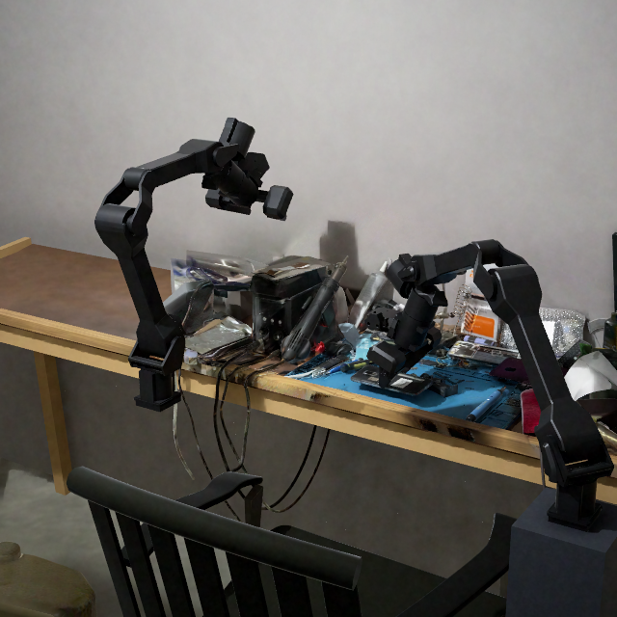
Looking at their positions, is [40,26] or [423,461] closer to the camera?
[423,461]

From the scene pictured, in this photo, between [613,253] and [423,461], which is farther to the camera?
[423,461]

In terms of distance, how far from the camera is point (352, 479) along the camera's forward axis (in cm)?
260.6

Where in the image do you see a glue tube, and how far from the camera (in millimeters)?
(380,280), 2315 millimeters

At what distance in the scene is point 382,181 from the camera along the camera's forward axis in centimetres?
226.5

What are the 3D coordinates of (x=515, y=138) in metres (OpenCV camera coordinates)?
(0.402, -0.331, 2.068)

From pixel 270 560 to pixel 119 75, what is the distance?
1.519 m

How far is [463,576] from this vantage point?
166.3 centimetres

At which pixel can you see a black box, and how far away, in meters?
(296, 286), 2.149 meters

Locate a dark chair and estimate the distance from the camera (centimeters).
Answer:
(269, 577), 202.5 centimeters

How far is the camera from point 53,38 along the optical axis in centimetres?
263.2

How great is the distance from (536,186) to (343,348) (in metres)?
0.508

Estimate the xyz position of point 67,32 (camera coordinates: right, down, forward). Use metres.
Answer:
(-0.587, -0.675, 2.600)

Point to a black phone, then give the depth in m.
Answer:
(407, 382), 2.012 m

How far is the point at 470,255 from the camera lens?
171.0 cm

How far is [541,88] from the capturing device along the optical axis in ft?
6.579

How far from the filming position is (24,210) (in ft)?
9.556

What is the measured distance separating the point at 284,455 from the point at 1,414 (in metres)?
1.074

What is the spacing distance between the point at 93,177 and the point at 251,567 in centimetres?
152.0

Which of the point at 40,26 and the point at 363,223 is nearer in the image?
the point at 363,223

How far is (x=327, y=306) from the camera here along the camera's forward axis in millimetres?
2135
